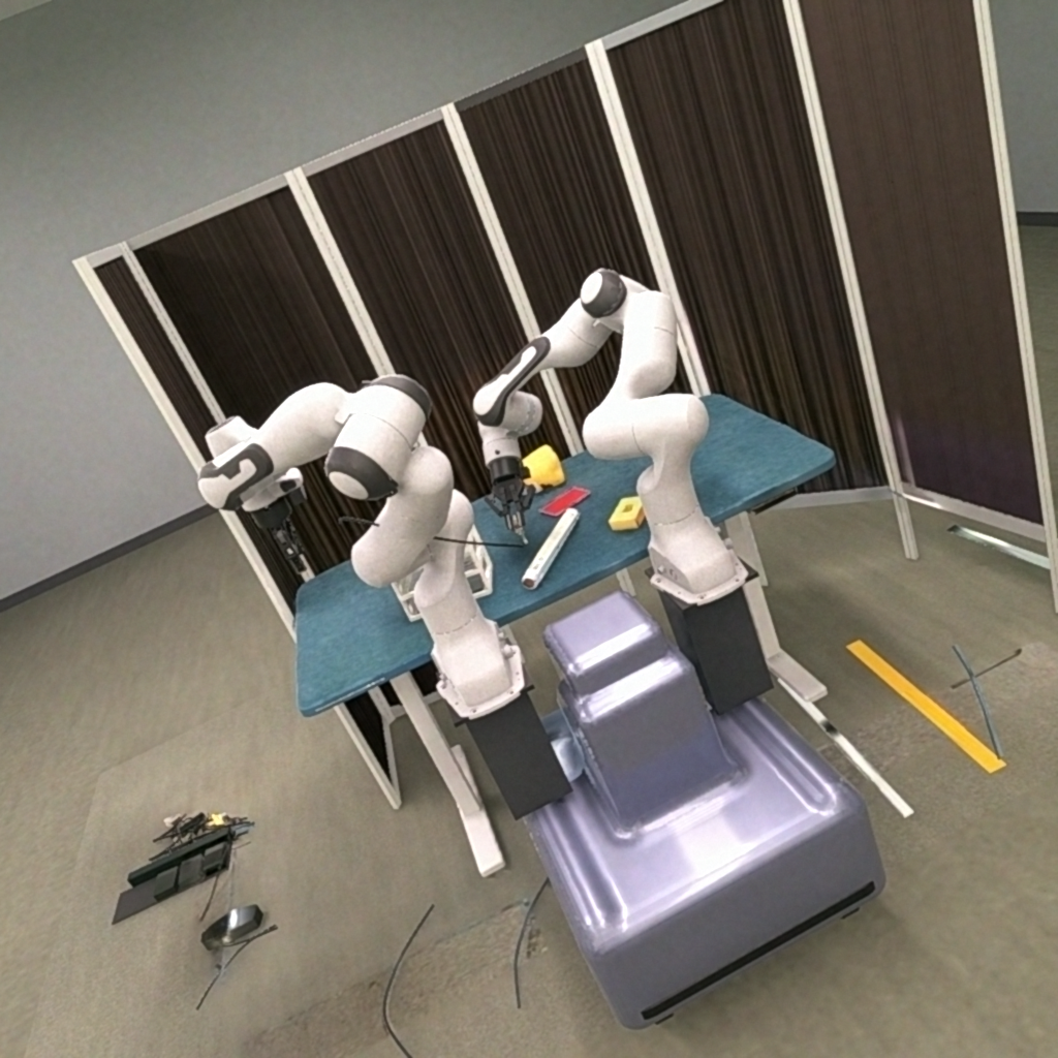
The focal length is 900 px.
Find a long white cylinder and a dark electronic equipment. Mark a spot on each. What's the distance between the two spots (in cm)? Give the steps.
Long white cylinder: pixel (567, 522), depth ~ 224.0 cm
Dark electronic equipment: pixel (183, 873), depth ~ 279.8 cm
Offset across the image ~ 160.6 cm
Depth offset = 279.8 - 224.0 = 55.8 cm
Straight-line distance = sqrt(offset across the image**2 + depth offset**2) = sqrt(160.6**2 + 55.8**2) = 170.0 cm
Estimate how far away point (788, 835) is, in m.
1.67
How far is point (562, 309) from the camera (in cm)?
282.9
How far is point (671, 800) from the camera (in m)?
1.80
